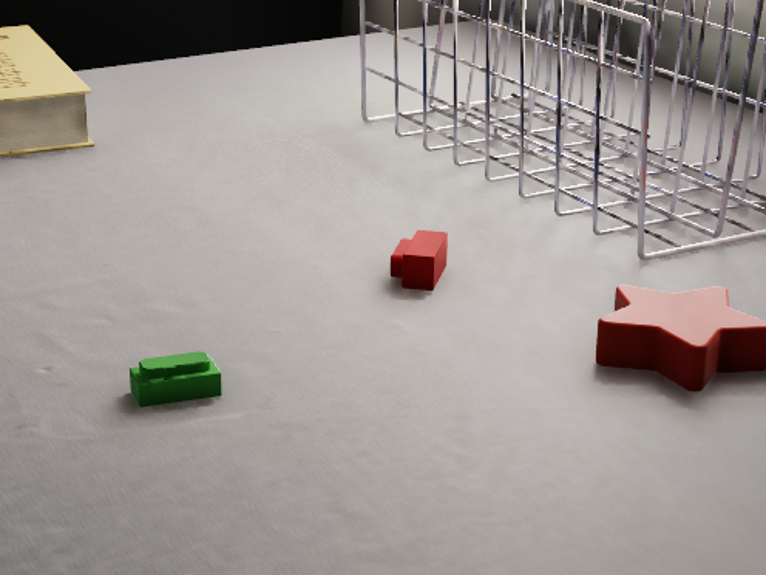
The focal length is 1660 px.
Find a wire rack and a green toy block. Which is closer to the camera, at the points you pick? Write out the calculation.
Wire rack: at (646, 79), depth ≈ 66.8 cm
Green toy block: at (206, 377), depth ≈ 58.2 cm
Comparison: 58.2 < 66.8
Closer: green toy block
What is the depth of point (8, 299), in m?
0.674
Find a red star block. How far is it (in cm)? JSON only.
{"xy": [689, 340], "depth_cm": 58.1}
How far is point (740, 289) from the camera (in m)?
0.672
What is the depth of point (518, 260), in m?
0.706
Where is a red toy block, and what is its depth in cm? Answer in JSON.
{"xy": [423, 271], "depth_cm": 67.2}
